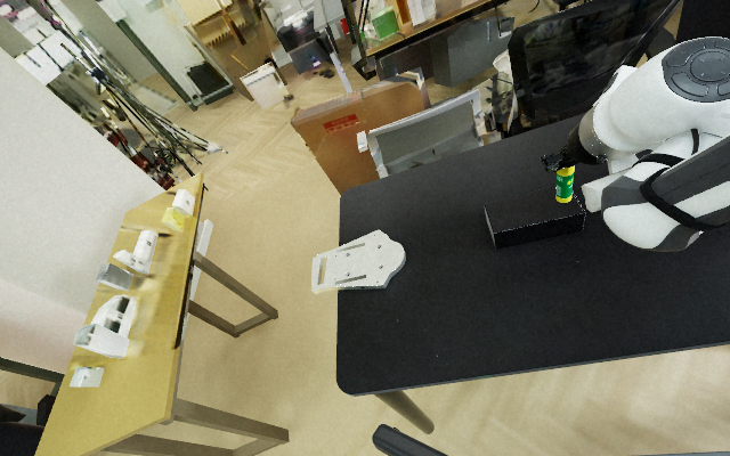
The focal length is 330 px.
How far is it from the surface at (663, 227) over to the glue stick near (566, 195), in millimeters? Return JSON.
=> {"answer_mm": 385}
How far is it from the surface at (408, 222) over to the black box near (501, 214), in millimeters? Return JSON.
=> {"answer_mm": 279}
How far is it from the surface at (722, 228) over to the surface at (535, 26), in millimeters? Return JSON.
=> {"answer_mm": 738}
How far is it from the surface at (488, 181) over to the surface at (382, 449), in millimeters? Return JSON.
=> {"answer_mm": 764}
